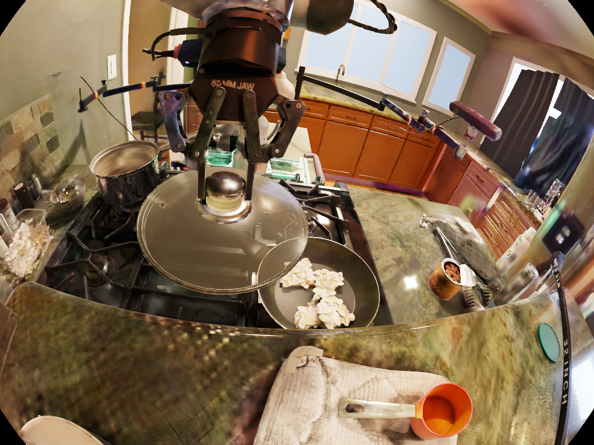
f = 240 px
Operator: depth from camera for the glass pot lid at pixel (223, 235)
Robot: about 0.216 m
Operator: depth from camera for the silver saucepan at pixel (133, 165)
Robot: about 0.549 m
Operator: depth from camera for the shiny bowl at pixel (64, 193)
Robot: about 0.477 m
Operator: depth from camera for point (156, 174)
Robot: about 0.504 m
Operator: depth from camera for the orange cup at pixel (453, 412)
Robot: about 0.150 m
